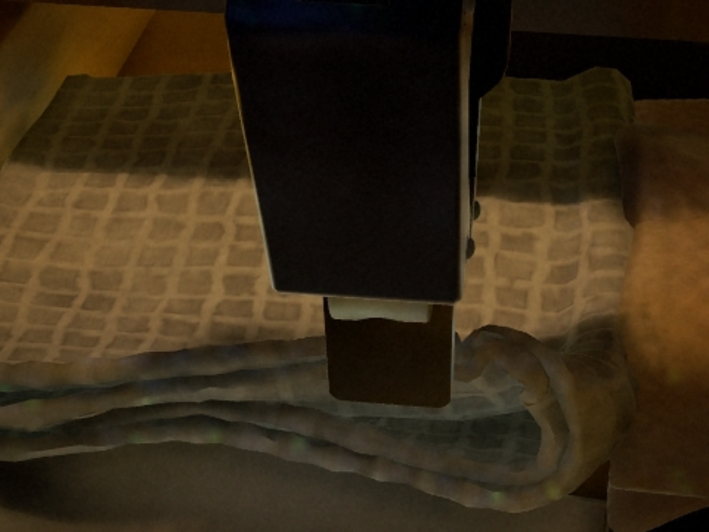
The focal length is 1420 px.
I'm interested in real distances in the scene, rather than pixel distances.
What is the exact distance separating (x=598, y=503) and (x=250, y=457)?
90 millimetres

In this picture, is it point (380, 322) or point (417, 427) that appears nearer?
point (380, 322)

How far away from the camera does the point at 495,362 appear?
314 millimetres

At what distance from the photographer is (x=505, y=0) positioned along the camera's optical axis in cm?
20.0

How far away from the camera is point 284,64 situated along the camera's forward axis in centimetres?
16.2

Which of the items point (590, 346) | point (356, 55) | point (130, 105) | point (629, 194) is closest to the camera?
point (356, 55)

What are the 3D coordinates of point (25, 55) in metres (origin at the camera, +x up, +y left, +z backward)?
(0.068, 0.107, -0.463)

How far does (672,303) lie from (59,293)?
0.167 meters

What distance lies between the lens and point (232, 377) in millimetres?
323

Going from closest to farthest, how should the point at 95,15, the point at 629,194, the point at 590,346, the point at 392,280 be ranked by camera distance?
the point at 392,280
the point at 590,346
the point at 629,194
the point at 95,15

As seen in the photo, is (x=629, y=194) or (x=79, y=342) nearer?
(x=79, y=342)

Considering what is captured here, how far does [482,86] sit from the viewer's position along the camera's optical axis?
205 mm

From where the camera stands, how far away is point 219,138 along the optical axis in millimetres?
452

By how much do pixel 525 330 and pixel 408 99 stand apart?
8.72 inches

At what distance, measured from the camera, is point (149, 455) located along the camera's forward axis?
0.369 metres

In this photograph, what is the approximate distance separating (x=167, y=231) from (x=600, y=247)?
12.6 cm

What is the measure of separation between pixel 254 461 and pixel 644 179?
143mm

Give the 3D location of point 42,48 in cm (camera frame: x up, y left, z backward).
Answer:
(7.3, 10.5, -47.8)

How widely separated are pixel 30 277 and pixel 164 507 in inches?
3.44

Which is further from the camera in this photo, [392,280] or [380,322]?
[380,322]

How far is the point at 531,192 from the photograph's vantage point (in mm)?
427

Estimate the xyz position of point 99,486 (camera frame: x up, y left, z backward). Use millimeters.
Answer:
(-56, 64, -359)

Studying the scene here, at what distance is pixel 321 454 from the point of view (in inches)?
12.98
